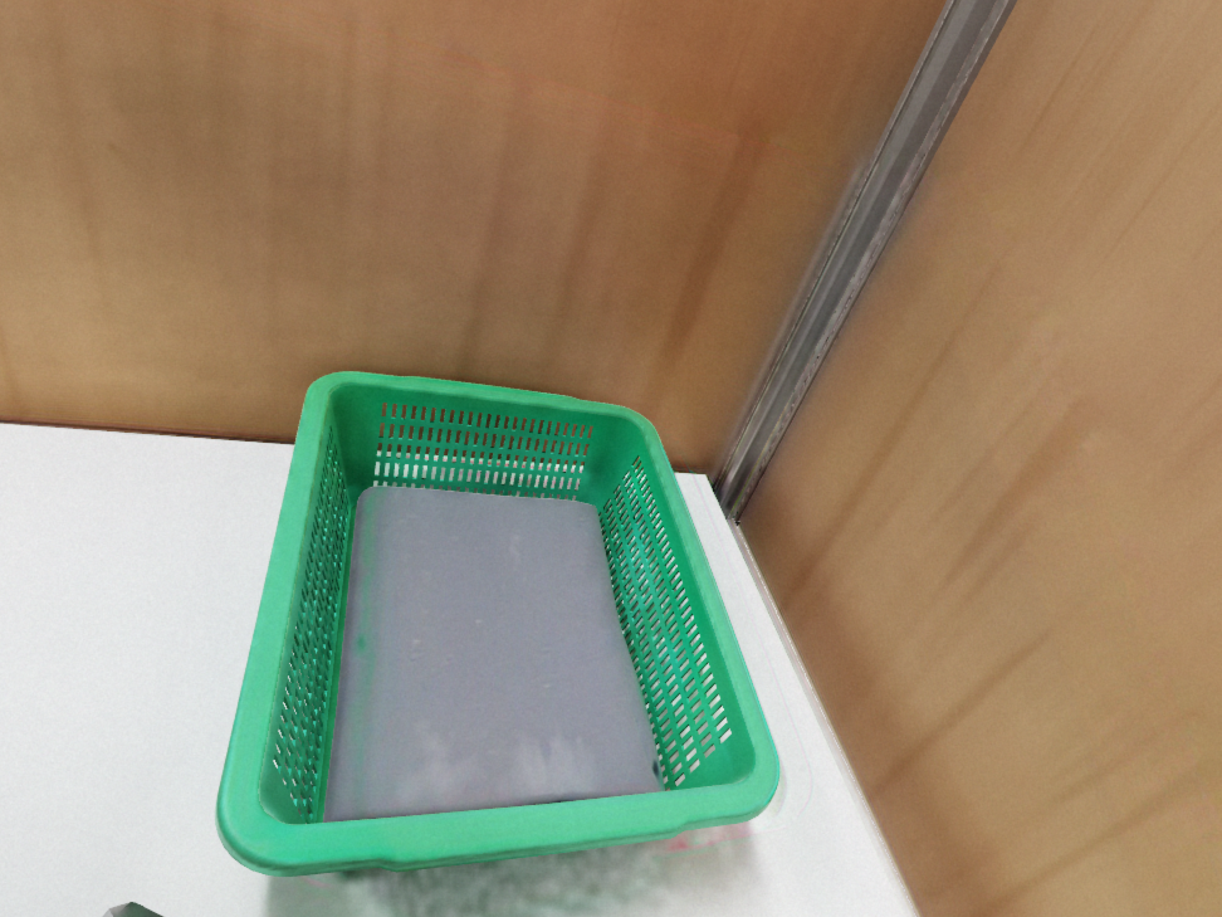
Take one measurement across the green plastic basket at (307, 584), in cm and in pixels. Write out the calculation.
Physical size ≈ 26.5 cm
Edges: (255, 626), (725, 608)
Size in pixels = √((725 - 255)² + (626 - 608)²) = 470 px
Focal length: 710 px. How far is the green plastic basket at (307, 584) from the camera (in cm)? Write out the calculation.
Depth = focal length · physical size / size in pixels = 710 · 26.5 / 470 = 40.0 cm
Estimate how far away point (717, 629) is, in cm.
44.4
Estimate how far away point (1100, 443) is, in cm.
40.8
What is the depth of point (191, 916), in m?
0.344
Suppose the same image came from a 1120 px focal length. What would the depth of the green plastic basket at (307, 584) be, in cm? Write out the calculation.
Depth = focal length · physical size / size in pixels = 1120 · 26.5 / 470 = 63.1 cm
